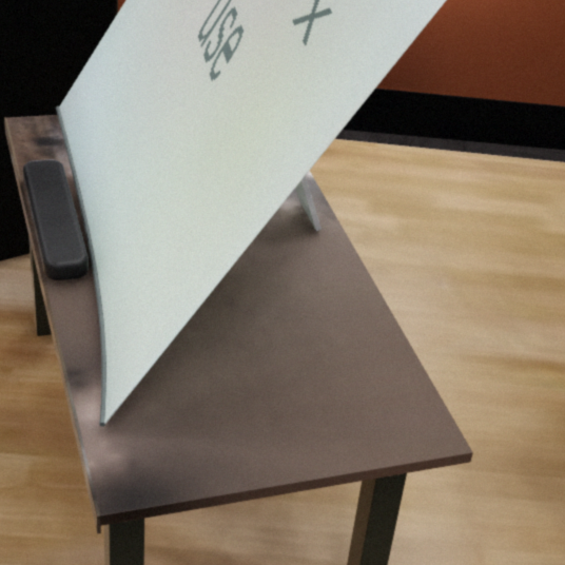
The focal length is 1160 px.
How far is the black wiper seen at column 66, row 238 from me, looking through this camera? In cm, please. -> 77.0
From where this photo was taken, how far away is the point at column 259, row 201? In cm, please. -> 62.0
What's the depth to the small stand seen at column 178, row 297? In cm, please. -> 64.6
